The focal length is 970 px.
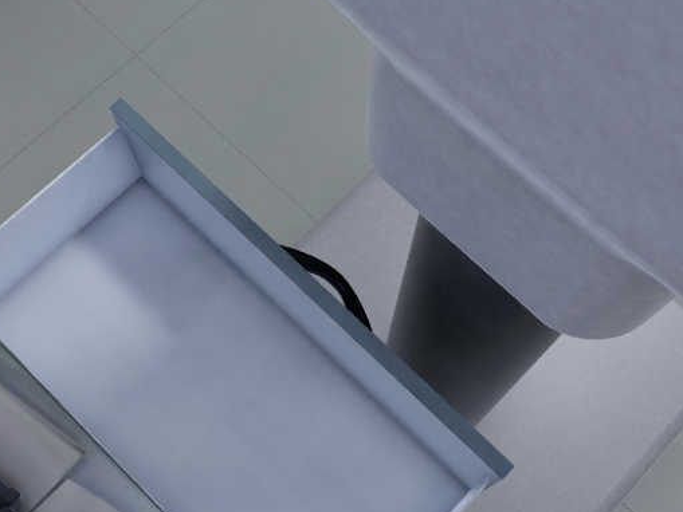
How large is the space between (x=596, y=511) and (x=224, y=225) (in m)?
0.626

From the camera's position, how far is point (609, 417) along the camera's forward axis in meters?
1.092

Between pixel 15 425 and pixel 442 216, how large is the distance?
0.272 meters

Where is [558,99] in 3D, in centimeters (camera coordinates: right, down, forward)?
(6.3, -4.6, 28.5)

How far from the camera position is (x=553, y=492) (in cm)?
106.4

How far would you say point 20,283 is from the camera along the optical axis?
2.336 feet

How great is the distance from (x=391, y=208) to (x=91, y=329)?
53.8 centimetres

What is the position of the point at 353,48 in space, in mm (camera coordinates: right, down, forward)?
(19, -324, 1534)

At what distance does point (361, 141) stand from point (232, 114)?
0.201 m

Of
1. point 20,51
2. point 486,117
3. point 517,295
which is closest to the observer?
point 486,117

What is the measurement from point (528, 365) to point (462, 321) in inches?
5.52

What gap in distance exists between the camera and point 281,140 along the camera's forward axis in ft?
4.857

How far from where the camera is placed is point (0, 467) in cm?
54.5

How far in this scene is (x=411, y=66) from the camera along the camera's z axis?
34.3cm

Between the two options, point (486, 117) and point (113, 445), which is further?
point (113, 445)

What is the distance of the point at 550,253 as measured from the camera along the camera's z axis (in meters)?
0.415

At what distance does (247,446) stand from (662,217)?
1.455 ft

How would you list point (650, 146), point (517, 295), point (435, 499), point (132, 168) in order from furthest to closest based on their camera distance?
point (132, 168), point (435, 499), point (517, 295), point (650, 146)

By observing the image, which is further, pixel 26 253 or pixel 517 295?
pixel 26 253

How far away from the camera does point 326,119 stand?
1.493 m

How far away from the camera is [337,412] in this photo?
685 millimetres

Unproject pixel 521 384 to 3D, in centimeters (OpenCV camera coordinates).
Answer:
(20.5, 14.6, 110.3)

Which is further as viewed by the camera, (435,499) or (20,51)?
(20,51)
